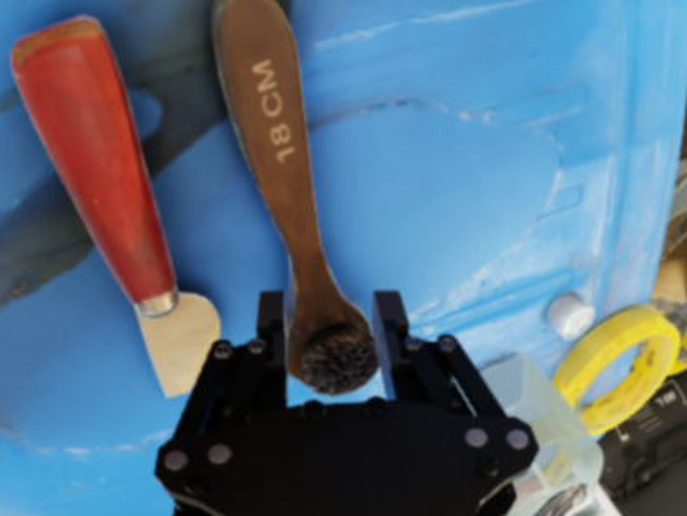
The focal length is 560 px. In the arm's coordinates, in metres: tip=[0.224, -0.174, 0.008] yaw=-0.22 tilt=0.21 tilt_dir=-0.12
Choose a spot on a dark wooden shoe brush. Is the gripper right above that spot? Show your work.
Dark wooden shoe brush: pixel (320, 313)
Where the gripper would land: (306, 258)
Error right in the picture ≈ 0.007 m
Error up in the picture ≈ -0.028 m
Picture right, in the arm's axes = (cos(yaw), sin(yaw)) = (cos(-0.22), sin(-0.22)) = (0.976, -0.218)
Picture up, in the arm's axes = (-sin(yaw), cos(yaw)) = (0.218, 0.976)
Move = error right × picture right + error up × picture up = 0.007 × (0.976, -0.218) + (-0.028) × (0.218, 0.976) = (0.001, -0.029) m
New position = tip + move = (0.224, -0.174) + (0.001, -0.029) = (0.225, -0.203) m
Distance to move = √(0.001² + (-0.029)²) = 0.029 m
Lined up (within 0.02 m)? 0.029 ≥ 0.02, so no
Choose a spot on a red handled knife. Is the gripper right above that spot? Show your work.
Red handled knife: pixel (93, 122)
Where the gripper would land: (306, 258)
Error right in the picture ≈ -0.068 m
Error up in the picture ≈ 0.065 m
Picture right, in the arm's axes = (cos(yaw), sin(yaw)) = (cos(-0.22), sin(-0.22)) = (0.976, -0.218)
Picture up, in the arm's axes = (-sin(yaw), cos(yaw)) = (0.218, 0.976)
Move = error right × picture right + error up × picture up = -0.068 × (0.976, -0.218) + 0.065 × (0.218, 0.976) = (-0.052, 0.078) m
New position = tip + move = (0.224, -0.174) + (-0.052, 0.078) = (0.172, -0.096) m
Distance to move = √((-0.052)² + 0.078²) = 0.094 m
Lined up (within 0.02 m)? 0.094 ≥ 0.02, so no
